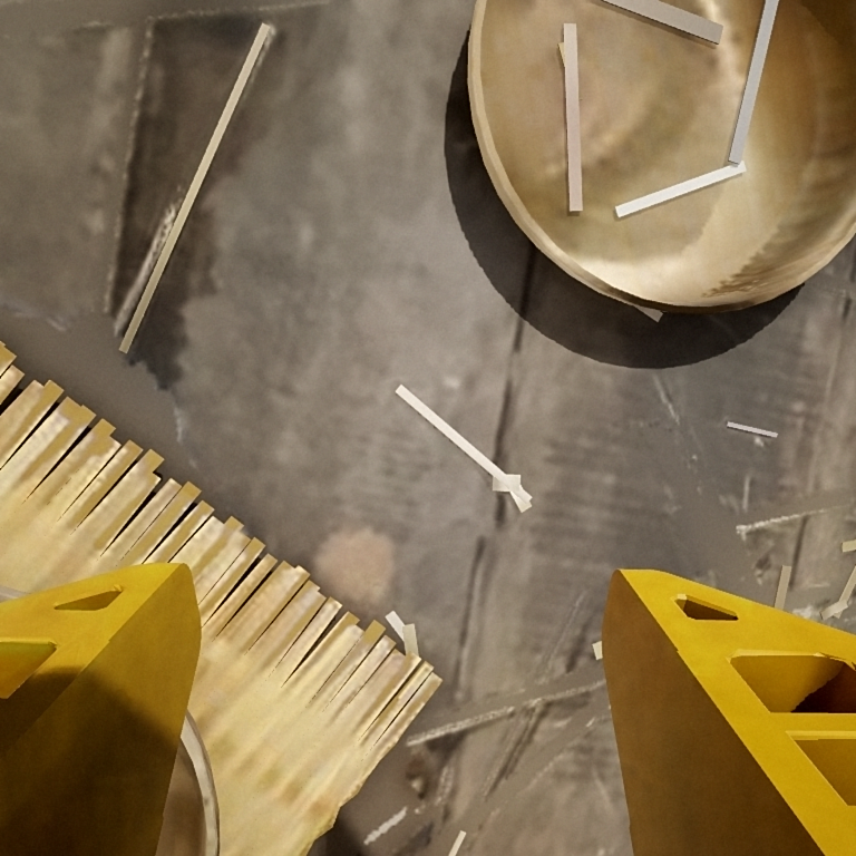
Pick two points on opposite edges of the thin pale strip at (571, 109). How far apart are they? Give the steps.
Real size ≈ 6.3 cm
Opposite edges: (566, 23), (579, 210)
Size in the image = √((579 − 566)² + (210 − 23)²) = 187 px
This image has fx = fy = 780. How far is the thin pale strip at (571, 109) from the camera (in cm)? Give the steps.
Distance from the camera = focal length × real size ÷ size in the image = 780 × 6.3 ÷ 187 = 26.3 cm
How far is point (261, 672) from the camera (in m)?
0.263
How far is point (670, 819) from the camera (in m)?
0.075
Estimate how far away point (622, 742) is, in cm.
9.1
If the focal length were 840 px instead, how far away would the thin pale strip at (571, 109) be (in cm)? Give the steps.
Distance from the camera = focal length × real size ÷ size in the image = 840 × 6.3 ÷ 187 = 28.3 cm
